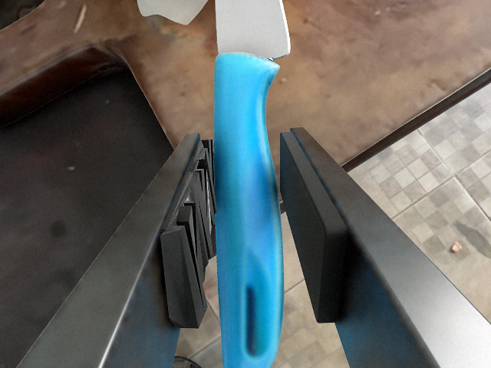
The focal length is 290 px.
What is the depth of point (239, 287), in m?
0.08
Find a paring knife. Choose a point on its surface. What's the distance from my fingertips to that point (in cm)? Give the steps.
Where the fingertips would meet: at (246, 164), depth ≈ 8.5 cm
Paring knife: at (252, 247), depth ≈ 8.2 cm
Forward = object depth - fingertip depth = 8.2 - 8.5 = -0.3 cm
Right of the fingertips ≈ 0.2 cm
Down from the fingertips ≈ 2.4 cm
Distance = √(forward² + right² + down²) = √((-0.3)² + 0.2² + 2.4²) = 2.4 cm
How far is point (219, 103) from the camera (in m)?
0.08
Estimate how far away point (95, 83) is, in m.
0.17
